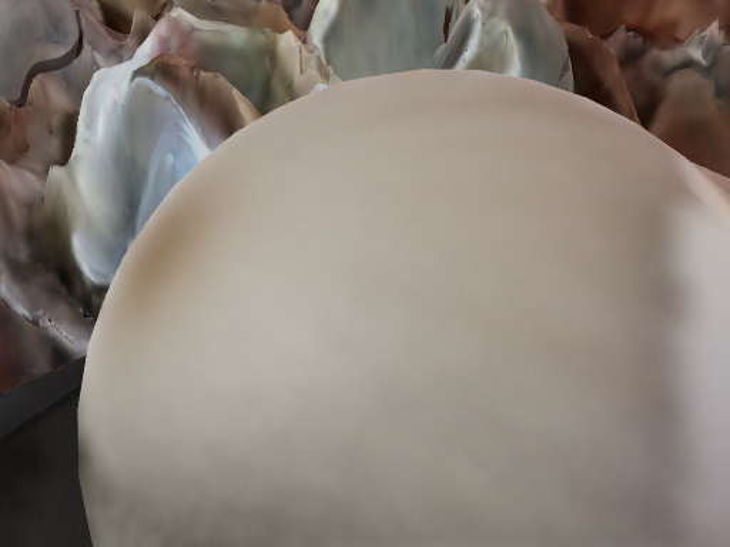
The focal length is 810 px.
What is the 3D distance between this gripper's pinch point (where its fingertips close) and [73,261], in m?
0.152

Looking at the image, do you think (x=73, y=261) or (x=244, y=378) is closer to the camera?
(x=244, y=378)

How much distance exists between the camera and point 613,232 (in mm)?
68

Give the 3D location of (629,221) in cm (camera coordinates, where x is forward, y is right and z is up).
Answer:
(6.9, 2.2, 0.4)

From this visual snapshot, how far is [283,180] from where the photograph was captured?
0.240 ft

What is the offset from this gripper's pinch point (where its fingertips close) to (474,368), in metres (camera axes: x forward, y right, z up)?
(-0.050, 0.002, 0.009)

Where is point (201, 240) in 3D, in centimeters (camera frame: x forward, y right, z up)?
(7.4, -1.5, 0.3)

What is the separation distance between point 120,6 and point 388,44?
122 millimetres

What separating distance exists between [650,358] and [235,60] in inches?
8.46

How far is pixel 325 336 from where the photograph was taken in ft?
0.208

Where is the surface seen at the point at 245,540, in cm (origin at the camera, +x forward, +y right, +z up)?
(6.4, -0.9, -2.1)

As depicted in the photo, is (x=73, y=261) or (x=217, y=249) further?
(x=73, y=261)

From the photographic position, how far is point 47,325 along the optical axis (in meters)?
0.221

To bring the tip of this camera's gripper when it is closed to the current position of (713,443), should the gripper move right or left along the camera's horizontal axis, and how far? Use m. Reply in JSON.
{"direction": "right", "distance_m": 0.021}

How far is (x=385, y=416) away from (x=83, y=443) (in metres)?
0.037

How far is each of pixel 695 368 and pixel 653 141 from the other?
0.089 ft

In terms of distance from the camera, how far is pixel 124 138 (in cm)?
24.3

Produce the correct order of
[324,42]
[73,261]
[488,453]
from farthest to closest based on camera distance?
1. [324,42]
2. [73,261]
3. [488,453]

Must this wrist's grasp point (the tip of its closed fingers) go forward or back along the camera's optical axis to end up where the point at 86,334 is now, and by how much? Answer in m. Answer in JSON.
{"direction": "forward", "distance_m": 0.119}

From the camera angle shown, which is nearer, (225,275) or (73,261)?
(225,275)

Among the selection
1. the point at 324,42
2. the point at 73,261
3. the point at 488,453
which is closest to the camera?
the point at 488,453

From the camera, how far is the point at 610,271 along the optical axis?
0.066m

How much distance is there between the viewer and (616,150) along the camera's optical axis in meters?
0.075

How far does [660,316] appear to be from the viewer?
65 millimetres

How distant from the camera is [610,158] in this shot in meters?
0.074
